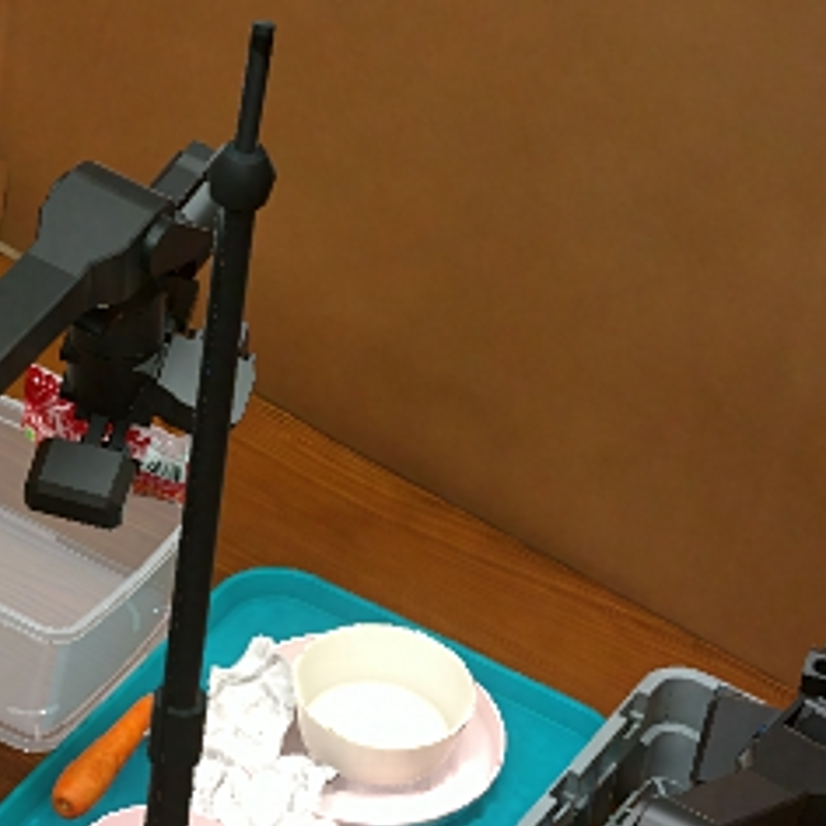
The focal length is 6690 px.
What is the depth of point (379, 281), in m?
4.50
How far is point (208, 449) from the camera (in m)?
3.52
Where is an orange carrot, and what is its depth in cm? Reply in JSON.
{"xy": [113, 747], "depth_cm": 429.6}
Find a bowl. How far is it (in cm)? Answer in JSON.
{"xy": [414, 694], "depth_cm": 438.6}
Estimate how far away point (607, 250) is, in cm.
435.9
